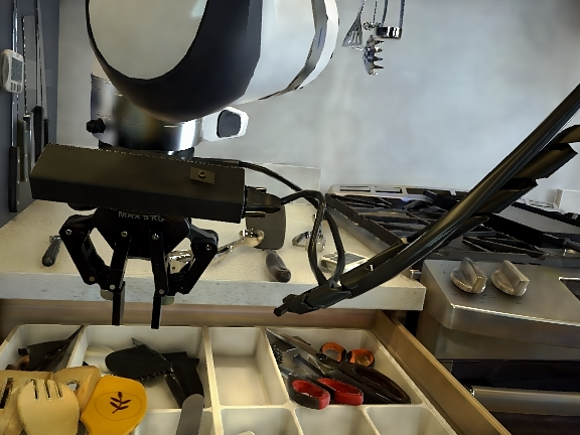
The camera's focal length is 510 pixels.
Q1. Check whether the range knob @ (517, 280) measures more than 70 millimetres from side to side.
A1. No

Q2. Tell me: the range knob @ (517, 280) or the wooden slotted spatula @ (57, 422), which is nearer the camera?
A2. The wooden slotted spatula

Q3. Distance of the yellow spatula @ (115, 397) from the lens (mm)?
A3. 584 millimetres

